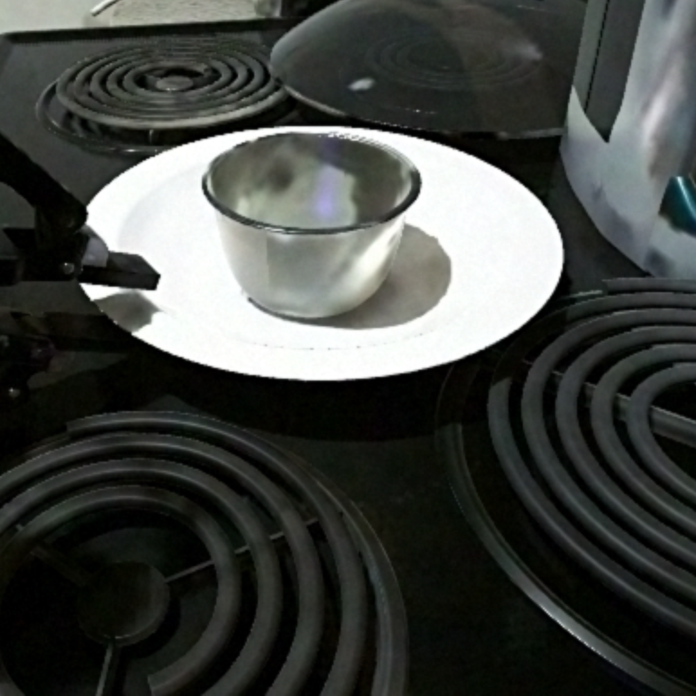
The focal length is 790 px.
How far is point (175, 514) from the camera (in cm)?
27.6
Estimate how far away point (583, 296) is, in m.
0.389
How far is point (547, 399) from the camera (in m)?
0.337
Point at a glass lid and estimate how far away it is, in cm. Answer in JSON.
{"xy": [366, 60], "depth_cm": 55.2}
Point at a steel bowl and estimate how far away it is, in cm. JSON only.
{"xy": [318, 193], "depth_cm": 42.4}
